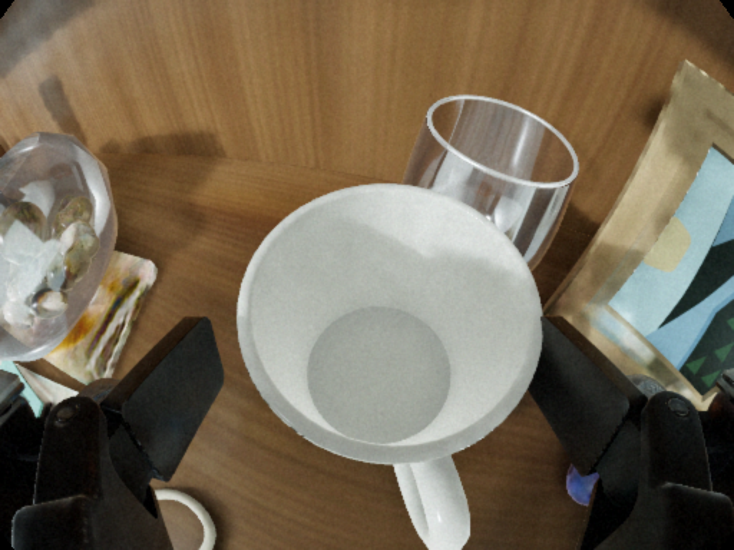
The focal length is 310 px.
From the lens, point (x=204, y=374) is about 6.6 centimeters away.
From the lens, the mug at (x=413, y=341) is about 15.5 centimeters away.
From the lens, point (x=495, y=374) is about 8.3 centimeters away.
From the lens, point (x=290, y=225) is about 8.6 centimeters away.
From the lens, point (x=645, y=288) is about 11.9 centimeters away.
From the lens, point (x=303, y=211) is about 8.8 centimeters away.
